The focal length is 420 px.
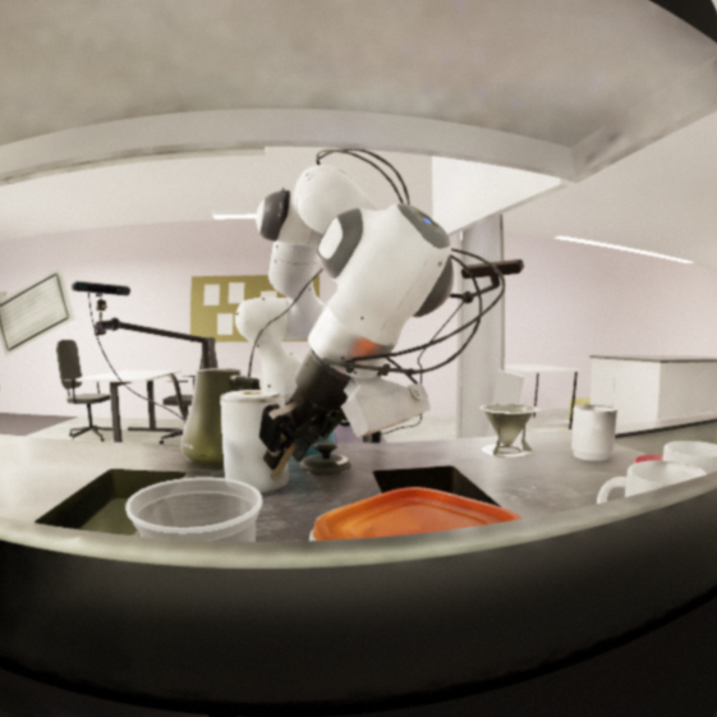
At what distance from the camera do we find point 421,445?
80.3 cm

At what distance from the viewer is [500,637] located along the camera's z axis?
196 mm

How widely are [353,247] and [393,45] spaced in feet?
0.72

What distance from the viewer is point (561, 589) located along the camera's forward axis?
0.20 metres

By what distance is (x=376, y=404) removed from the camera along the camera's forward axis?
0.41m

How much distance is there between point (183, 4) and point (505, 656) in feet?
1.82

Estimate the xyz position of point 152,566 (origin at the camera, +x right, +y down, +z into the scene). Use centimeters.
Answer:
(-10.5, 10.2, 17.2)

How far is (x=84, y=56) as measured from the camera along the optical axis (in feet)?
0.95

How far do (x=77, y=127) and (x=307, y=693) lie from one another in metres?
0.67

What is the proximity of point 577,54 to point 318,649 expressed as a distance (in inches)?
21.02

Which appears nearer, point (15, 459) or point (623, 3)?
point (623, 3)

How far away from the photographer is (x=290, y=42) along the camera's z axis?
1.074ft

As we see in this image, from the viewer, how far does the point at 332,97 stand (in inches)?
17.21

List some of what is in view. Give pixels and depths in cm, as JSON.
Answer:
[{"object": "white mug", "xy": [601, 419], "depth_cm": 61.1}, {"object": "metal coffee dripper", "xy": [506, 416], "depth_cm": 68.8}]

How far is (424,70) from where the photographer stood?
37.3cm

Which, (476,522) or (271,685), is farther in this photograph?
(476,522)

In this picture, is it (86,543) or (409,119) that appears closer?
(86,543)

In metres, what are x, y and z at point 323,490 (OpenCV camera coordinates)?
(-0.050, 0.182, 0.558)
